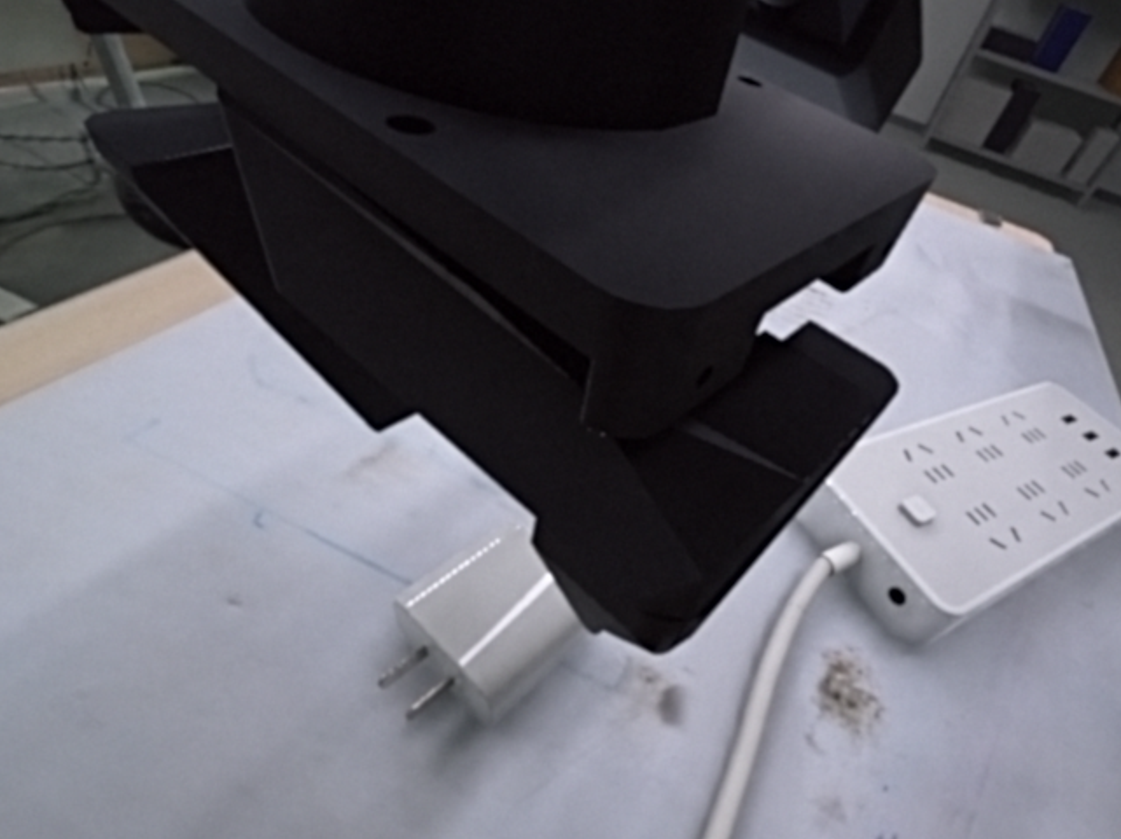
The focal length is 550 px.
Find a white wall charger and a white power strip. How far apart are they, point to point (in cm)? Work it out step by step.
White wall charger: at (494, 642), depth ≈ 16.4 cm
White power strip: at (1050, 474), depth ≈ 27.7 cm
Offset in the image plane ≈ 25.4 cm
Depth offset = 27.7 − 16.4 = 11.3 cm
Straight-line distance = √(offset in the image plane² + depth offset²) = √(25.4² + 11.3²) = 27.8 cm
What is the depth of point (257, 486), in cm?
21.3
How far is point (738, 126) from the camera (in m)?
0.066
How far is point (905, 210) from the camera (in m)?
0.070
